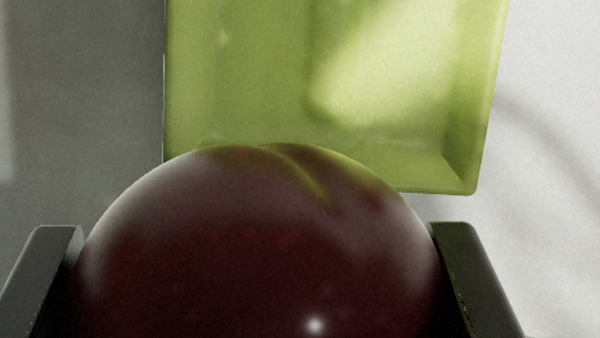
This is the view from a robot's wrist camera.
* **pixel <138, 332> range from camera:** 10.0 cm
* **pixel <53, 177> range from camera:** 20.7 cm
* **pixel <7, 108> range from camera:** 20.0 cm
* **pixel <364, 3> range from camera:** 14.1 cm
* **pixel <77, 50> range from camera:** 19.5 cm
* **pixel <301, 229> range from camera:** 10.2 cm
